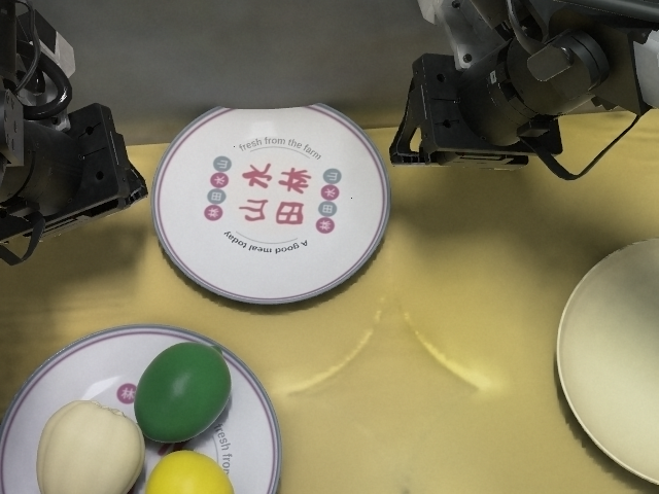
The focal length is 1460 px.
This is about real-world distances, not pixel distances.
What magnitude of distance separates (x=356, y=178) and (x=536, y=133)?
0.23m

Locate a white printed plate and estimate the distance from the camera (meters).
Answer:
(286,225), 1.094 meters

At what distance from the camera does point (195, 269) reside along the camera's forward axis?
1066 mm

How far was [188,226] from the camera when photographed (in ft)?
3.58

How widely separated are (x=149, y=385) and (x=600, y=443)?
0.31m

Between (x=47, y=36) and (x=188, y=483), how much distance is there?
0.31 metres

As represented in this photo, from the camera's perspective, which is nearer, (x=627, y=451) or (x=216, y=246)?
(x=627, y=451)

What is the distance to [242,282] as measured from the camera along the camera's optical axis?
3.500ft

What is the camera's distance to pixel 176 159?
43.67 inches

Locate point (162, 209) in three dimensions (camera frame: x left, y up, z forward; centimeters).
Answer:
(12.5, 2.8, 108.8)

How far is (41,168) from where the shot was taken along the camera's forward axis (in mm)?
894

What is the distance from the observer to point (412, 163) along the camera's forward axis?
975 mm

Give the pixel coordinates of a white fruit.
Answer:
[109, 447]

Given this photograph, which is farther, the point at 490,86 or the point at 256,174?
the point at 256,174

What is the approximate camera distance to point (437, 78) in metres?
0.92

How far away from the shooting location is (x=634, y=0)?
74.0cm

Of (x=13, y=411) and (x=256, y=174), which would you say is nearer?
(x=13, y=411)

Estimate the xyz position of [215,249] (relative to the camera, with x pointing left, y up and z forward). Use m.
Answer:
(0.085, -0.002, 1.084)

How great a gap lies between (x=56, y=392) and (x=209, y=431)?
0.367 feet

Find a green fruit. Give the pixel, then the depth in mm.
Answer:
(182, 397), 969 mm
